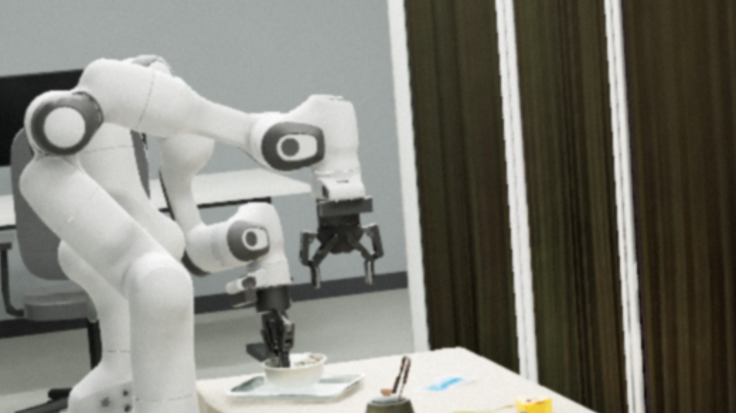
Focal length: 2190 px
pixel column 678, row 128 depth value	13.8 feet
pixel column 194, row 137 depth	14.4 feet
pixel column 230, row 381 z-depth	15.3 feet
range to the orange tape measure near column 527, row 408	13.4 feet
